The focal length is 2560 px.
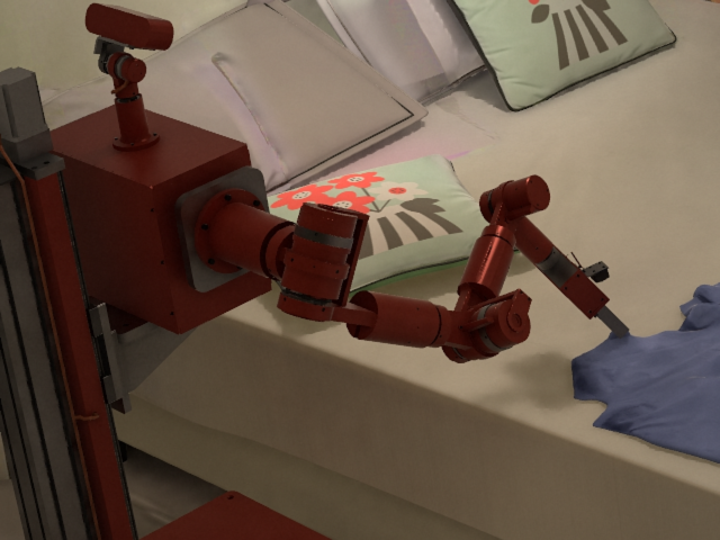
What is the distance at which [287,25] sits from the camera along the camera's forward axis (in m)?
4.915

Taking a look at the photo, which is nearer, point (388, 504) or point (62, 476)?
point (62, 476)

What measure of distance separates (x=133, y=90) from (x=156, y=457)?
1.318 meters

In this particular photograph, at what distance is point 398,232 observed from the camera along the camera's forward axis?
4.217 meters

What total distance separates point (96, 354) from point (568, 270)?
723 millimetres

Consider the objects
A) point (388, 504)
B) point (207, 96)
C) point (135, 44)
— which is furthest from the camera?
point (207, 96)

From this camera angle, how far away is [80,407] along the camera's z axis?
358.0cm

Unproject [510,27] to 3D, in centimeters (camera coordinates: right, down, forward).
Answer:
(28.8, -46.5, 491.7)

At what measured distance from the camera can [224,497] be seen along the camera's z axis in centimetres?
423.9

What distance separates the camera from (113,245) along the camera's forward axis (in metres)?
3.590

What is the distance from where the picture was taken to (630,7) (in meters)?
5.034

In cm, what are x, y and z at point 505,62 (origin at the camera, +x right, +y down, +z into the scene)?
(27.9, -39.7, 490.5)

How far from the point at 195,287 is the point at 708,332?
34.57 inches

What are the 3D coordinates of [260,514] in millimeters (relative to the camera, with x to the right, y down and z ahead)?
(-162, 398, 4173)

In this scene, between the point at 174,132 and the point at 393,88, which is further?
the point at 393,88

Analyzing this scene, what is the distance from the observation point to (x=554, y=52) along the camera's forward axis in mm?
4924

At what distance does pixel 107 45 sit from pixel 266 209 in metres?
0.318

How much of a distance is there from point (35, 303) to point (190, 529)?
0.774 m

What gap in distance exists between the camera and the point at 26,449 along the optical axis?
11.734 feet

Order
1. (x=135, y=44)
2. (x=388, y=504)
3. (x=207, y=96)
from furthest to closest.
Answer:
(x=207, y=96), (x=388, y=504), (x=135, y=44)

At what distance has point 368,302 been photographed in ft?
11.236

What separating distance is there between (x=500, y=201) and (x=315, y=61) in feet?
3.863

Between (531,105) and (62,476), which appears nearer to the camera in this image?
(62,476)
